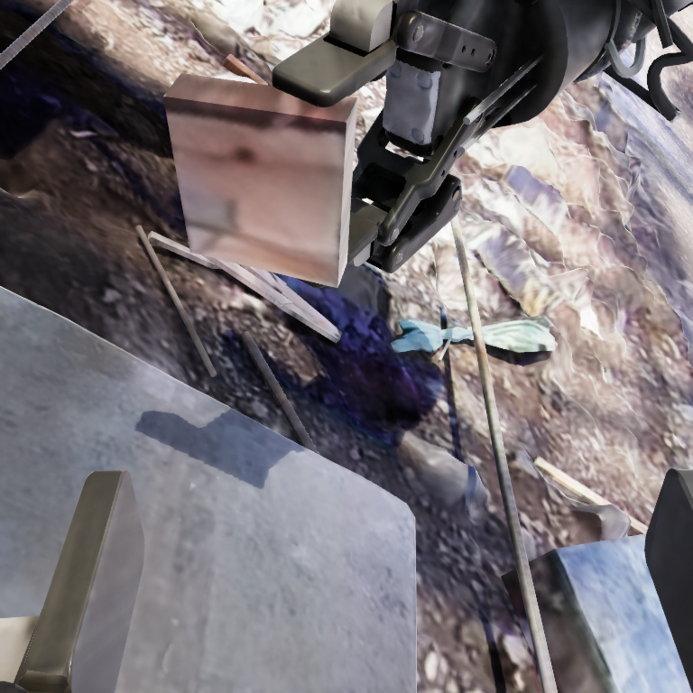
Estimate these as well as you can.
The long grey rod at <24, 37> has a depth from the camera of 0.685 metres.
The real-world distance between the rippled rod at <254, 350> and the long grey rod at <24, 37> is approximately 0.324 metres.
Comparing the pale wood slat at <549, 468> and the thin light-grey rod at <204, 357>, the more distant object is the pale wood slat.
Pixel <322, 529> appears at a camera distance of 0.425 metres.
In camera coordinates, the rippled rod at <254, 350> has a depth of 0.660 metres.
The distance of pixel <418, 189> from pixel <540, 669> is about 0.363 metres.
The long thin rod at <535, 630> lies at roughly 0.556 metres from the camera.
